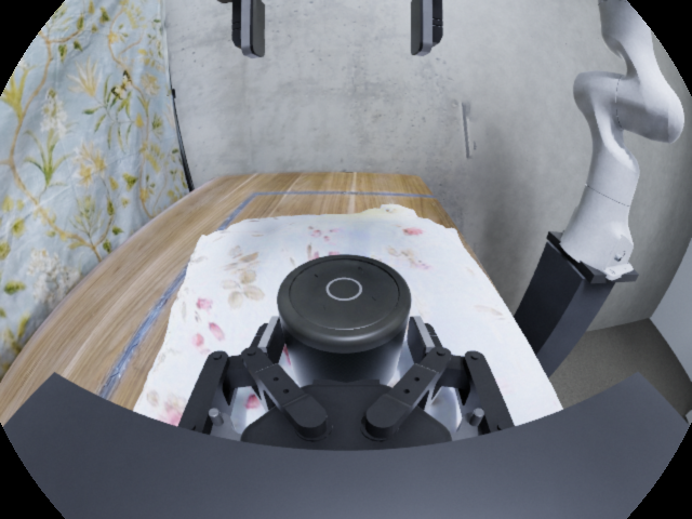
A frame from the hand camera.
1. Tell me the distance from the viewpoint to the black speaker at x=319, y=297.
Approximately 15 cm.
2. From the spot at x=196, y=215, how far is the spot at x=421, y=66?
Approximately 77 cm.
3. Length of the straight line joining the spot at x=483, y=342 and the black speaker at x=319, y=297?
Approximately 13 cm.
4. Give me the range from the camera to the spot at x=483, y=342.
Approximately 18 cm.
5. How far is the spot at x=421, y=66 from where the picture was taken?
Approximately 64 cm.
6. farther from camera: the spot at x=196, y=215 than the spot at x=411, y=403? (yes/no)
Yes.
